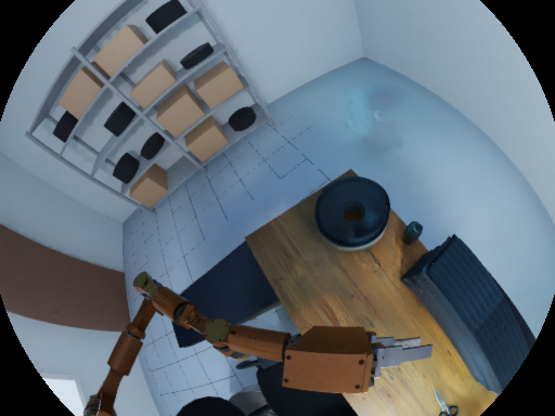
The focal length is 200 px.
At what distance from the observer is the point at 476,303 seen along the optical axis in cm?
19.9

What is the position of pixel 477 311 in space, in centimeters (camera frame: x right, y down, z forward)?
(35.8, 18.5, 19.3)

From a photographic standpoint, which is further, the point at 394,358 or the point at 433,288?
the point at 433,288

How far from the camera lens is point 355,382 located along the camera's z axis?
0.398 ft

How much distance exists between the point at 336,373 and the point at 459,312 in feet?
0.92

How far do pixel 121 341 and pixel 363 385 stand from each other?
0.54m

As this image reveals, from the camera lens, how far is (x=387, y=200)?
457 millimetres

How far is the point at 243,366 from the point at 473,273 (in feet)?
2.50

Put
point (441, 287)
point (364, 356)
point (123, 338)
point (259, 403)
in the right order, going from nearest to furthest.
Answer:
1. point (364, 356)
2. point (441, 287)
3. point (123, 338)
4. point (259, 403)

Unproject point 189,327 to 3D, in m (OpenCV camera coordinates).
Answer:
(-0.174, 0.236, 0.318)

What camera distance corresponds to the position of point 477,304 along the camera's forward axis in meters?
0.20

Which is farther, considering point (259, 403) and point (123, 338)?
point (259, 403)

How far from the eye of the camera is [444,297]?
24.3 centimetres

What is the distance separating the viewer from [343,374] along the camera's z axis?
0.13 m

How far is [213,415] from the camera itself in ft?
1.31

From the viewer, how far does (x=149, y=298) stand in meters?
0.43

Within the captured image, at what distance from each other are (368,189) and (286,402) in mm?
904
